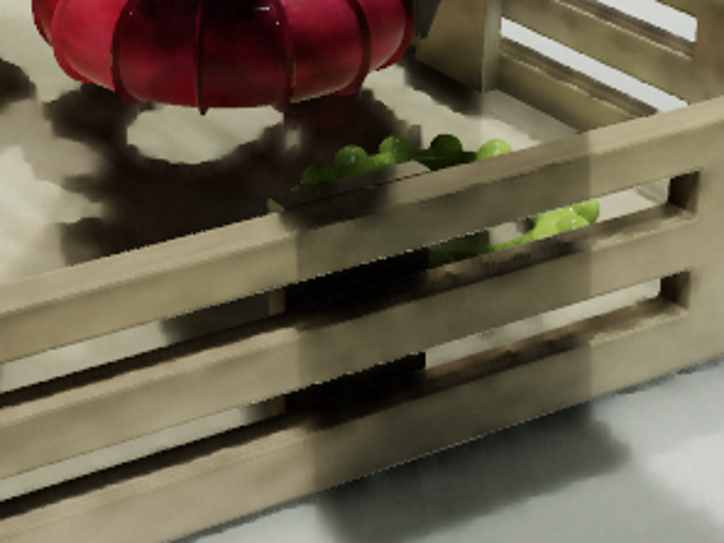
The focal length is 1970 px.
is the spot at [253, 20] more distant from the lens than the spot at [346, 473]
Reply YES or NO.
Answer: YES.
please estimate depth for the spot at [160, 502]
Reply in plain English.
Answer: The spot at [160, 502] sits 33 centimetres from the camera.
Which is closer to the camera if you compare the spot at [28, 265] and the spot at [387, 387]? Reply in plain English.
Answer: For the spot at [28, 265] versus the spot at [387, 387], closer to the camera is the spot at [387, 387].
